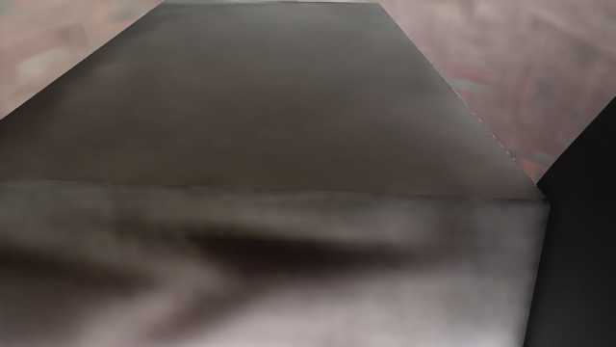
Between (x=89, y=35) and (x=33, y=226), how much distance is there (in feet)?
0.63

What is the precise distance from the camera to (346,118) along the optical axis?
88 millimetres

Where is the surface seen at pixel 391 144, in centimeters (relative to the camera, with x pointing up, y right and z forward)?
(0.4, 1.0, 7.8)

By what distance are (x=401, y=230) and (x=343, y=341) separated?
0.051 ft

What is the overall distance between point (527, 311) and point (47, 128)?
2.37 inches

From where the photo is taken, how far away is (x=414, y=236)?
0.215ft

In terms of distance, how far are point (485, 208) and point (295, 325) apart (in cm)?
2.4

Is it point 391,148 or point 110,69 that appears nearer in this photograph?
point 391,148

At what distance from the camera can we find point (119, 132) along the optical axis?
80mm

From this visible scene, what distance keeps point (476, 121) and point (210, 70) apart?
4.7 centimetres

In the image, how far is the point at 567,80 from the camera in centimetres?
24.4

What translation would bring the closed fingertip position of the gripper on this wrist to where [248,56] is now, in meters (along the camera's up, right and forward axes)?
(0.033, -0.002, 0.042)

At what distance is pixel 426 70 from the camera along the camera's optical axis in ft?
0.38

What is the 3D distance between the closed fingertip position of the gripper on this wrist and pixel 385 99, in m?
0.03

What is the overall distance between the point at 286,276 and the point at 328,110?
0.03 metres

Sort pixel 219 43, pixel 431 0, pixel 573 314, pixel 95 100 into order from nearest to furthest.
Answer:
pixel 573 314 < pixel 95 100 < pixel 219 43 < pixel 431 0

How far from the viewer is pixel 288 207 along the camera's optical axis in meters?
0.07

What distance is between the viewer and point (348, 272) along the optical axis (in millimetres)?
68

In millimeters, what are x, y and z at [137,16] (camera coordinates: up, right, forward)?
(59, -65, 247)

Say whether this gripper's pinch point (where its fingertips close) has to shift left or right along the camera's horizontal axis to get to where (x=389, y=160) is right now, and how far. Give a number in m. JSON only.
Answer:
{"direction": "right", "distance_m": 0.018}

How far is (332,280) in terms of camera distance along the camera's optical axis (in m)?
0.07

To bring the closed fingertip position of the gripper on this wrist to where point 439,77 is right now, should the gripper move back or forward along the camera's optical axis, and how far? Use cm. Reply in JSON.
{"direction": "forward", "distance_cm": 3.0}

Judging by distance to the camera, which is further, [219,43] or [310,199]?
[219,43]

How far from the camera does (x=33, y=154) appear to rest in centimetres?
7.2

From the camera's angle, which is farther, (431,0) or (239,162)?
(431,0)

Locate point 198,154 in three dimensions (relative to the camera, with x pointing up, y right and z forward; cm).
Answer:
(0.2, -1.2, 7.3)

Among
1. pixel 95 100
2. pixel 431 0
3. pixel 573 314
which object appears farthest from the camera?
pixel 431 0
